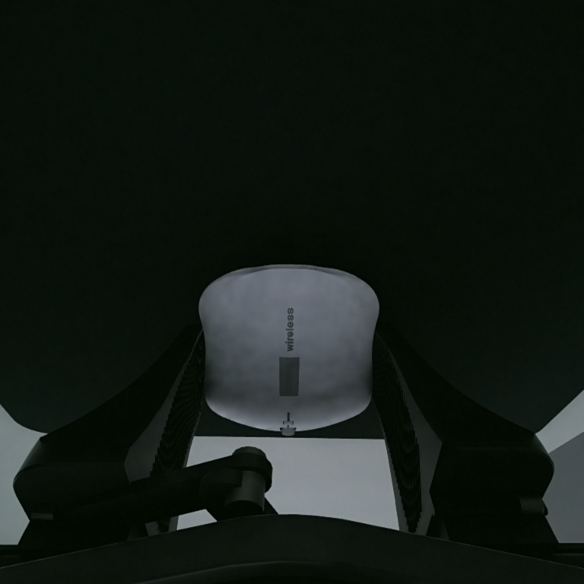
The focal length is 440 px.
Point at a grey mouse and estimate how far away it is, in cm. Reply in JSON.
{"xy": [299, 338], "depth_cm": 12.0}
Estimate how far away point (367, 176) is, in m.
0.14
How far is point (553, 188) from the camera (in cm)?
14.1
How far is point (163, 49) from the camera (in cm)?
11.0
